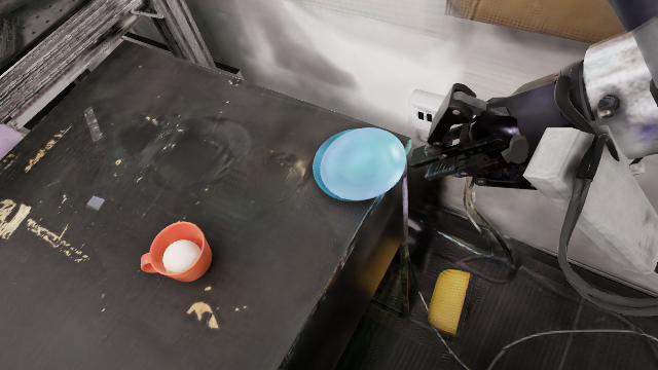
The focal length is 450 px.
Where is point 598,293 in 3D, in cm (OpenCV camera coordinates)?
(13.2, 5.3, 22.3)

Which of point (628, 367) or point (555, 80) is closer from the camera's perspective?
point (555, 80)

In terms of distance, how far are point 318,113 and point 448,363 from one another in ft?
2.602

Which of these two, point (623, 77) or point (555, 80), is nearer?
point (623, 77)

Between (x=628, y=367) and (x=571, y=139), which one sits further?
(x=628, y=367)

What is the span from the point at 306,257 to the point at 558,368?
2.855 feet

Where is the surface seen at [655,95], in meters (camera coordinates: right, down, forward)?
(0.154, -0.042, 0.214)

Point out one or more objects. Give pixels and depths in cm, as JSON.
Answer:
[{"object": "yellow block", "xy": [447, 311], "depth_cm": 109.3}, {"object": "orange-red cup", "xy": [169, 236], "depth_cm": 48.7}, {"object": "blue plate", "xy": [345, 176], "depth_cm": 51.4}]

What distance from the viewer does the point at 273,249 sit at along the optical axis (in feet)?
1.622

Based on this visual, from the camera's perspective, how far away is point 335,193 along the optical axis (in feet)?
1.635

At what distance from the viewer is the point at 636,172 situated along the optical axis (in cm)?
30.8

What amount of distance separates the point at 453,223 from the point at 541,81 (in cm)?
93.9

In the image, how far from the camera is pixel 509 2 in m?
0.597

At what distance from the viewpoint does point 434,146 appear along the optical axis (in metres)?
0.414

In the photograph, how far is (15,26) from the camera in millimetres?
662

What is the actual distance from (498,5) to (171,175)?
48.2cm

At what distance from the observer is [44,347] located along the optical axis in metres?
0.476

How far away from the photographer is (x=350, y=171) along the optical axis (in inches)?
20.36
